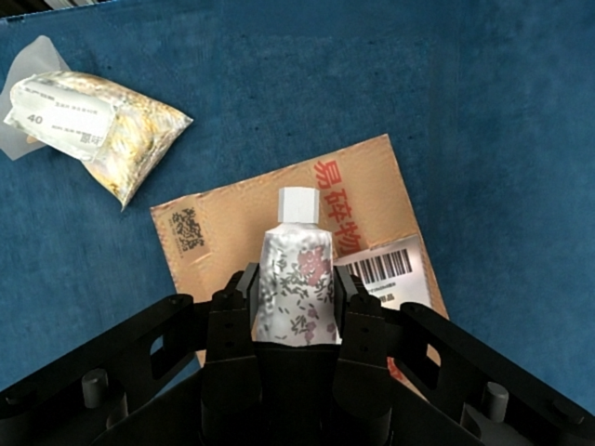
Operator: Which object has the greater depth, point (160,440) or the snack bag at (98,119)? Reply in plain English.
Robot: In this photo, of point (160,440) and the snack bag at (98,119), the more distant one is the snack bag at (98,119).
Operator: How far off is point (199,285) from the snack bag at (98,119)? Reply in plain English.
Robot: Point (199,285) lies at a distance from the snack bag at (98,119) of about 16.7 centimetres.
Operator: What is the distance between the camera and point (473,386)? Reply in plain English.
Robot: The photo places point (473,386) at a depth of 7.8 centimetres.
Operator: What is the distance between the camera and point (110,373)? Reply in plain English.
Robot: Along the camera's viewing axis, point (110,373) is 7.6 centimetres out.
Operator: What is the depth value of point (524,384)? Reply in plain English.
Robot: In this image, the depth of point (524,384) is roughly 7.1 centimetres.
Operator: What's the z-distance of point (363,160) from the camera? Reply in plain English.
Robot: Measured from the camera, point (363,160) is 20.7 centimetres away.
